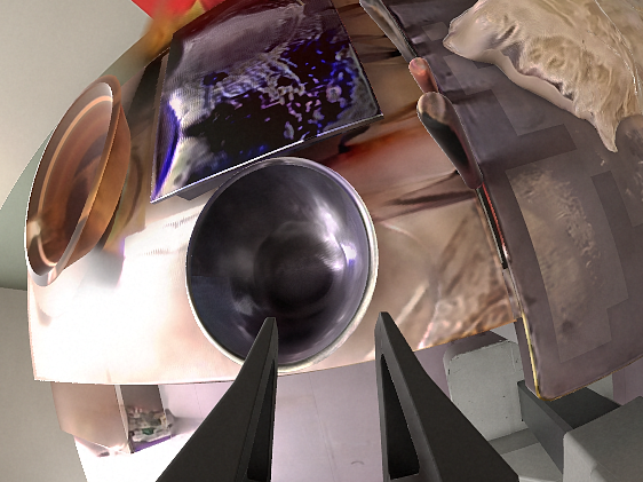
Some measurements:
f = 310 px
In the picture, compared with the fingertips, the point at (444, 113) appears higher.
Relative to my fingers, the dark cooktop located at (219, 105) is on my left.
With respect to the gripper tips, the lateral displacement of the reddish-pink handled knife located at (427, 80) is 3.9 inches right.
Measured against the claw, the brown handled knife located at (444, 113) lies right.
